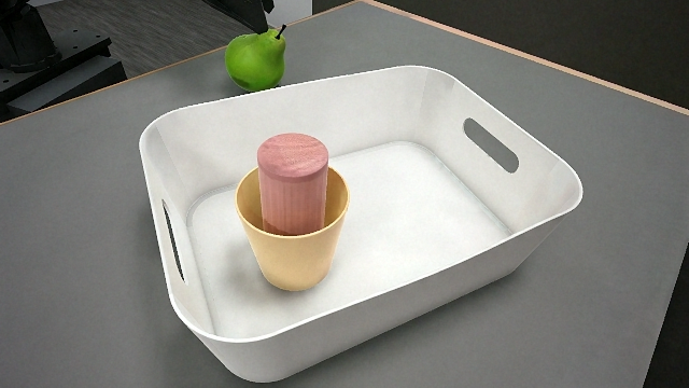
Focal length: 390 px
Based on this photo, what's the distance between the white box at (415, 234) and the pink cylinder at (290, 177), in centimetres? 15.6 centimeters
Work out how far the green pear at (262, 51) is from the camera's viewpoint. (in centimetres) 43.9 centimeters
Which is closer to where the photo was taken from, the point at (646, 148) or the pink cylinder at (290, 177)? the pink cylinder at (290, 177)
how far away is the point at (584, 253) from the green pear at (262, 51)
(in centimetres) 38.2 centimeters
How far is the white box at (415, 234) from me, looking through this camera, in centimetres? 34.2 centimeters
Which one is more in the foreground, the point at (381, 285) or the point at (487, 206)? the point at (381, 285)
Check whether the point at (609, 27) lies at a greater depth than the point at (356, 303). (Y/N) Y
